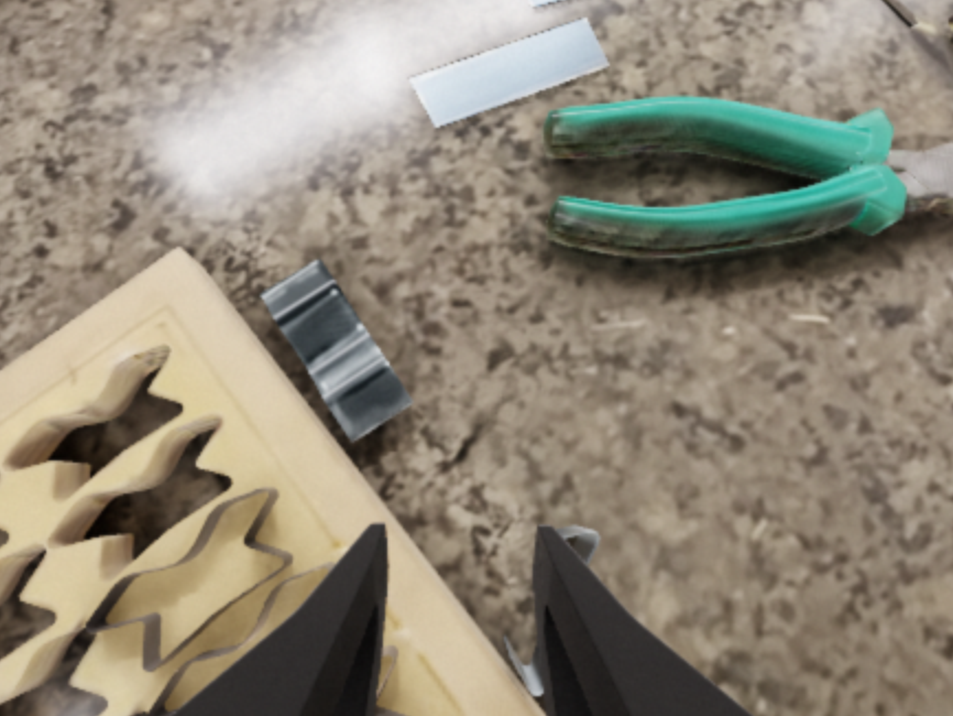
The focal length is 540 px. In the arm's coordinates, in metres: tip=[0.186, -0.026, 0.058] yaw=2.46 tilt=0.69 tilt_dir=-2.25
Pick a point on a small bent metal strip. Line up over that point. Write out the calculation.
Small bent metal strip: at (331, 364)
Where the gripper would land: (458, 525)
Gap right in the picture ≈ -0.043 m
Gap up in the picture ≈ 0.053 m
Picture right, in the arm's axes = (cos(yaw), sin(yaw)) = (cos(2.46), sin(2.46)) = (-0.777, 0.630)
Picture up, in the arm's axes = (-sin(yaw), cos(yaw)) = (-0.630, -0.777)
Move = gap right · picture right + gap up · picture up = -0.043 · (-0.777, 0.630) + 0.053 · (-0.630, -0.777) = (0.000, -0.068) m
Goal = tip + move = (0.186, -0.026) + (0.000, -0.068) = (0.186, -0.094) m
Length of the move = √(0.000² + (-0.068)²) = 0.068 m
Lined up already (within 0.02 m)? 0.068 ≥ 0.02, so no
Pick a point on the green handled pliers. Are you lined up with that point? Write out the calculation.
Green handled pliers: at (892, 183)
Where the gripper would land: (458, 525)
Gap right in the picture ≈ 0.144 m
Gap up in the picture ≈ 0.114 m
Picture right, in the arm's axes = (cos(yaw), sin(yaw)) = (cos(2.46), sin(2.46)) = (-0.777, 0.630)
Picture up, in the arm's axes = (-sin(yaw), cos(yaw)) = (-0.630, -0.777)
Move = gap right · picture right + gap up · picture up = 0.144 · (-0.777, 0.630) + 0.114 · (-0.630, -0.777) = (-0.184, 0.002) m
Goal = tip + move = (0.186, -0.026) + (-0.184, 0.002) = (0.002, -0.024) m
Length of the move = √((-0.184)² + 0.002²) = 0.184 m
Lined up (within 0.02 m)? 0.184 ≥ 0.02, so no
